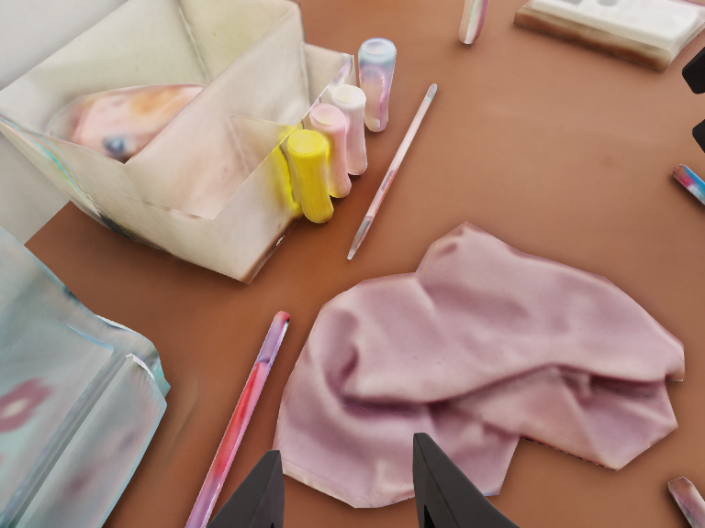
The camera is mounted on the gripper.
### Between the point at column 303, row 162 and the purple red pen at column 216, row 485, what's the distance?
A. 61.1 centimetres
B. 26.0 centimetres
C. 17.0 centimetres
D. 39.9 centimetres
C.

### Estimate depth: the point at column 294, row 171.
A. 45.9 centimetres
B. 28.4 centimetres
B.

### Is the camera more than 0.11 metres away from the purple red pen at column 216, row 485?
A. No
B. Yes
B.

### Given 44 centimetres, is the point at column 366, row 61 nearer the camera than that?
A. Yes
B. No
A.

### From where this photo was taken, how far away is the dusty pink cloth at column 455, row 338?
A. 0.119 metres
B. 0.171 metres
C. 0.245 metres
C.

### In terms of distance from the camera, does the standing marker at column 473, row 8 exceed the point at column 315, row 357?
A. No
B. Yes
B.

